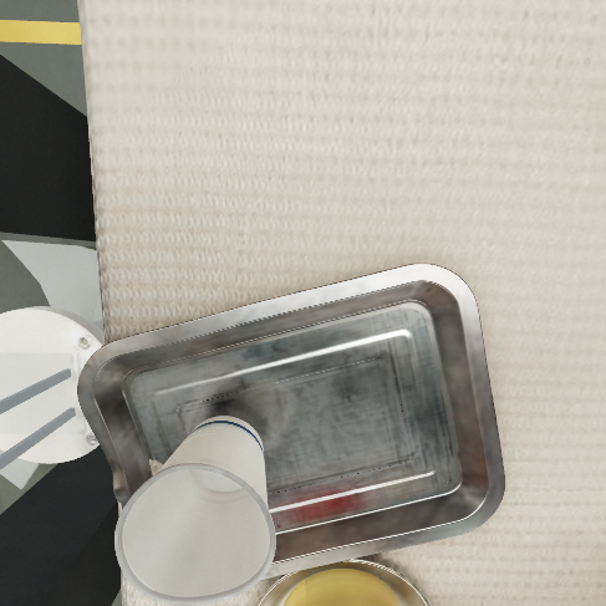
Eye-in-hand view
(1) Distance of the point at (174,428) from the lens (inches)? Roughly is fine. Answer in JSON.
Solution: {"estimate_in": 10}
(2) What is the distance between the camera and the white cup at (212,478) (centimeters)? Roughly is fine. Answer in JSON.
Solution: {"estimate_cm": 24}
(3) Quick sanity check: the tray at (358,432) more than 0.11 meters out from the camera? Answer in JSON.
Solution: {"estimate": true}
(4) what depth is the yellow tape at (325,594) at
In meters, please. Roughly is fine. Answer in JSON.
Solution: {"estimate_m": 0.24}
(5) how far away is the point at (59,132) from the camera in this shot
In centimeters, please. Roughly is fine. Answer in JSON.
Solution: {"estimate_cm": 39}
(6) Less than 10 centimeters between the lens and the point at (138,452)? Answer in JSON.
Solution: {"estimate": false}
